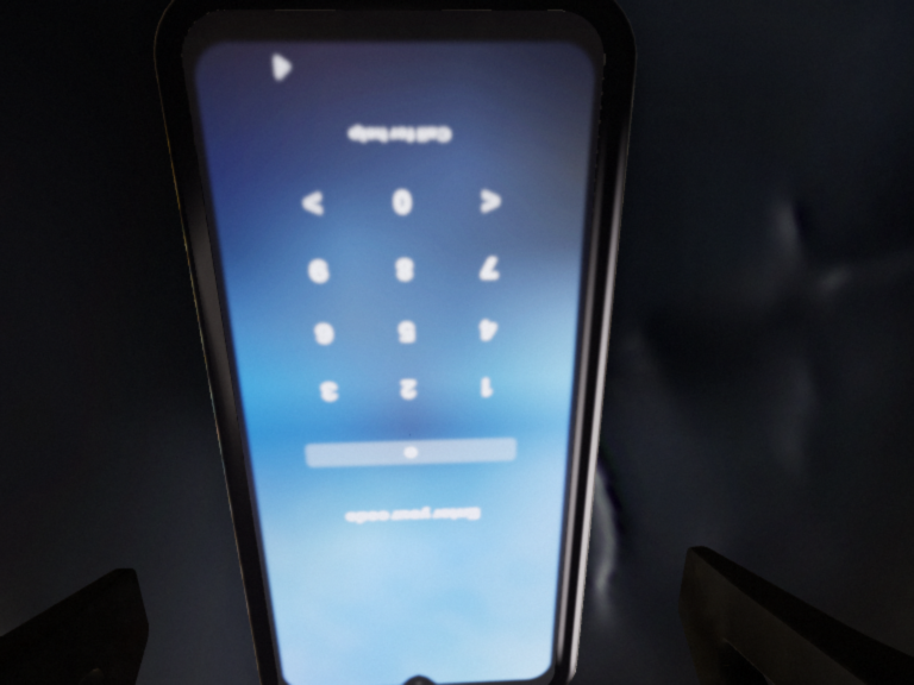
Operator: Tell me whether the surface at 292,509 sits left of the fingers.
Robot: yes
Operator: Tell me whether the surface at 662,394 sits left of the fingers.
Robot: no
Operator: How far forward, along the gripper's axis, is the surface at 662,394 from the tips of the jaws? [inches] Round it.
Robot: about 2 inches
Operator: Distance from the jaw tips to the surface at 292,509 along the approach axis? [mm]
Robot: about 36 millimeters
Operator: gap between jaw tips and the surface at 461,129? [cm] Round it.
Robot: about 8 centimeters
